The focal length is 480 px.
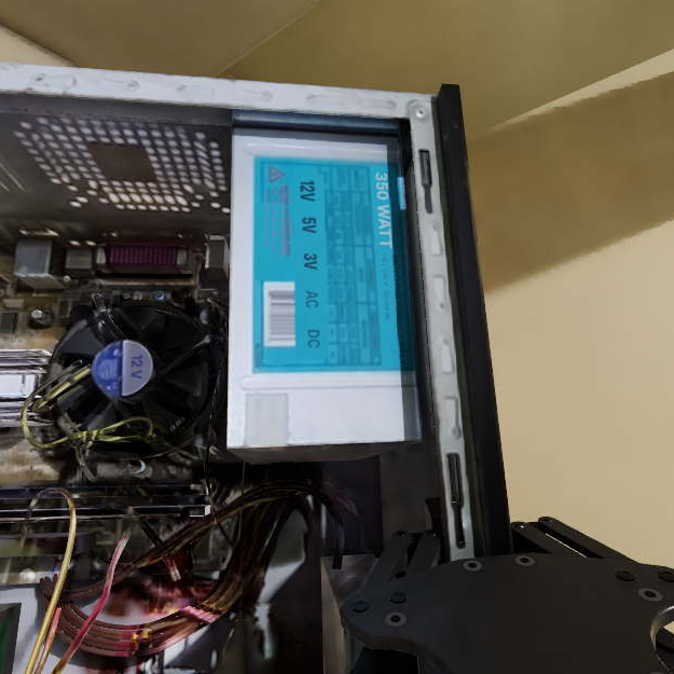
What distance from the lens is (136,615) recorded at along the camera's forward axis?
0.29 meters

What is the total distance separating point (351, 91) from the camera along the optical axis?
0.662 feet

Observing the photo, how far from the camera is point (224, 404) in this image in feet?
1.04

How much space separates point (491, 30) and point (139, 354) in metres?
0.68

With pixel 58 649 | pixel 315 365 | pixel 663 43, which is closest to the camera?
pixel 315 365

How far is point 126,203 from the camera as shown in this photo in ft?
0.93

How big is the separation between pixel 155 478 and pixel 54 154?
189 millimetres

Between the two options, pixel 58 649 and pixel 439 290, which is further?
pixel 58 649

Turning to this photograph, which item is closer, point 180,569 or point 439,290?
point 439,290

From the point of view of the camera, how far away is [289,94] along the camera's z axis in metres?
0.20

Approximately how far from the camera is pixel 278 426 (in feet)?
0.56

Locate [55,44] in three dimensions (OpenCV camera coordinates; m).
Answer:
(-0.270, -0.282, 0.477)

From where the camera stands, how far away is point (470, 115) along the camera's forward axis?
863 millimetres

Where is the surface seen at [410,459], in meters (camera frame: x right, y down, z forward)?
(0.039, 0.064, 0.248)

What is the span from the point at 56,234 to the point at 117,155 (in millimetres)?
108

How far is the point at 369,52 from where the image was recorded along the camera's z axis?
2.262 feet

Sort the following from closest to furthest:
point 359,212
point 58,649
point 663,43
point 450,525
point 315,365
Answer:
1. point 450,525
2. point 315,365
3. point 359,212
4. point 58,649
5. point 663,43

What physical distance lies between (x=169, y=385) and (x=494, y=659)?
0.22 meters

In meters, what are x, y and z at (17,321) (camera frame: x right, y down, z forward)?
(-0.206, -0.010, 0.320)

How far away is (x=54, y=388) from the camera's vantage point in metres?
0.26

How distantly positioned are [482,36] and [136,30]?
47.1 centimetres

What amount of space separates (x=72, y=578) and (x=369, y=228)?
26.3cm
